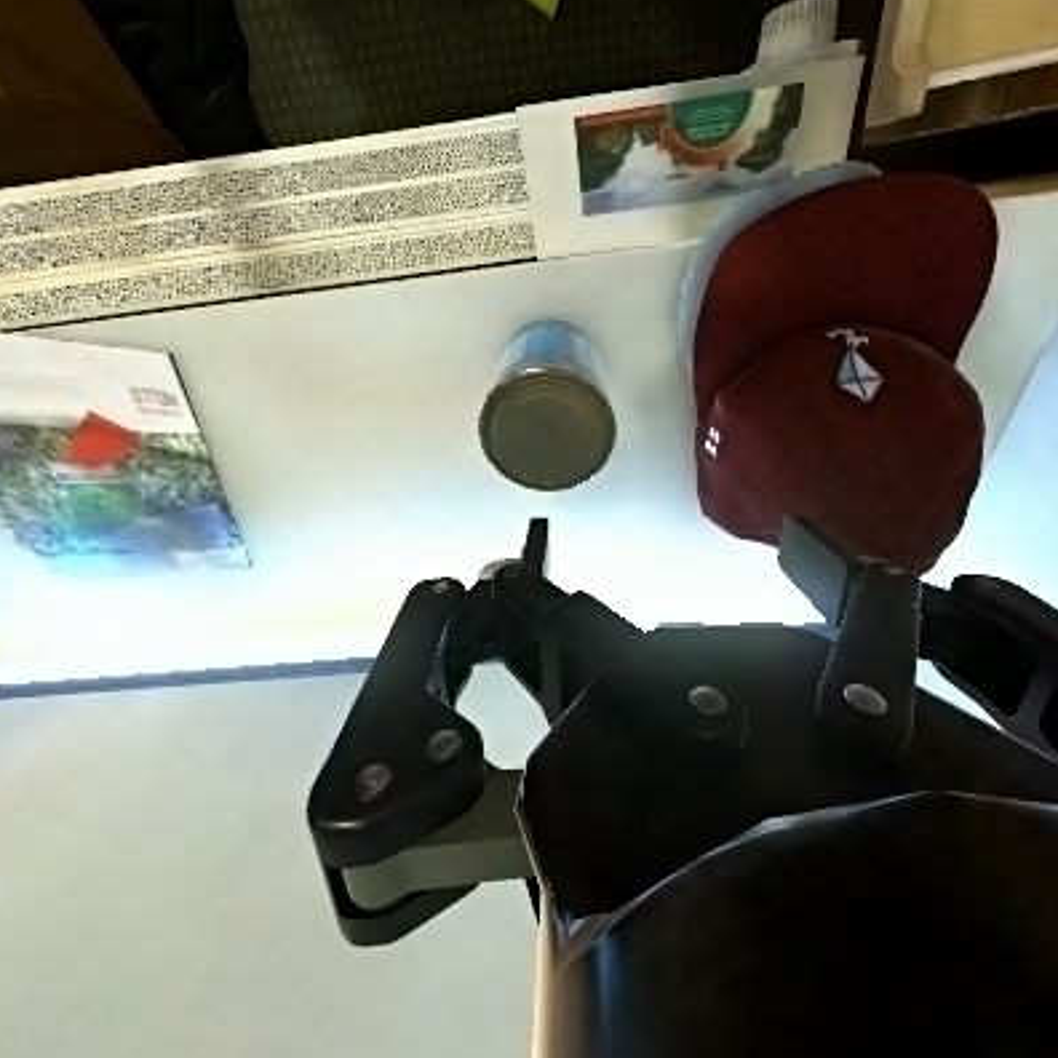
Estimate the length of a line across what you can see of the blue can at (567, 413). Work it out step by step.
True span ≈ 7.1 cm
Edges: (491, 384), (616, 432)
Apparent span = √((616 − 491)² + (432 − 384)²) = 134 px
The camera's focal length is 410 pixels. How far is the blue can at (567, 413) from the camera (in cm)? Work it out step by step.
Depth = focal length × true span / apparent span = 410 × 7.1 / 134 = 21.7 cm
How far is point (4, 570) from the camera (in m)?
0.416
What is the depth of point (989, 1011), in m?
0.023
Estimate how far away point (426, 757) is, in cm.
6.0
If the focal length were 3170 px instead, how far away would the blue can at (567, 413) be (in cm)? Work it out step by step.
Depth = focal length × true span / apparent span = 3170 × 7.1 / 134 = 168.0 cm
